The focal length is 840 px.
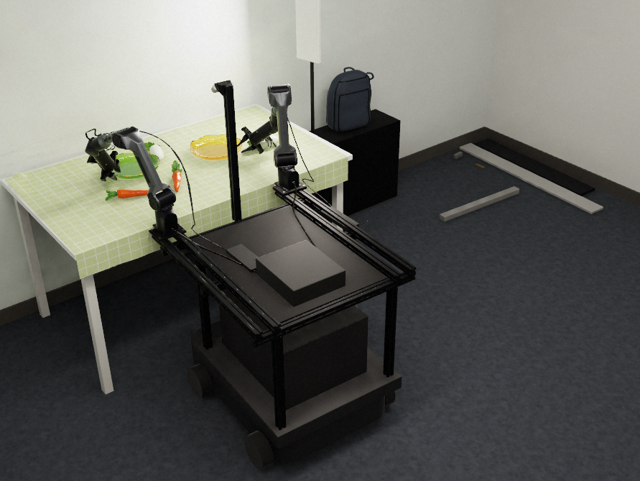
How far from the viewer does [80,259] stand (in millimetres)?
3243

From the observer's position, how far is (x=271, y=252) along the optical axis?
329.9cm

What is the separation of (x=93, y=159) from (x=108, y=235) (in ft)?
1.431

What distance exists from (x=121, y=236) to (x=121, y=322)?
88.0 cm

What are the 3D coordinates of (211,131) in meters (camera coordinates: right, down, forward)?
(-0.540, -0.543, 4.179)

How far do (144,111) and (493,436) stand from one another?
7.257 ft

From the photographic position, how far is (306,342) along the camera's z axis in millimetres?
3115

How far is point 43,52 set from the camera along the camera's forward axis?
11.977ft

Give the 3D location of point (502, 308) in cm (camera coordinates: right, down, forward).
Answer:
(89.9, 33.3, 417.0)

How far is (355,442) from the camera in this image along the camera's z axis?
11.177 ft

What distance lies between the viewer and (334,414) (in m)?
3.229

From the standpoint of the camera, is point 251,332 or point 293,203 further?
point 293,203

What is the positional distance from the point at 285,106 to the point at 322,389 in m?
1.170

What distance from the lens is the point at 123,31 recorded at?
151.47 inches

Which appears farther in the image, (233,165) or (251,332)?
(233,165)

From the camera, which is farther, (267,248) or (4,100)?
(4,100)

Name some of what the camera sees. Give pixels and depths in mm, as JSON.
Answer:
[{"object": "grey bar", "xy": [444, 216], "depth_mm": 4868}, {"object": "backpack", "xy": [348, 95], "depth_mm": 4620}, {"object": "yellow plate", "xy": [218, 149], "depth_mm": 3990}]

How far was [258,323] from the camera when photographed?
10.539 ft
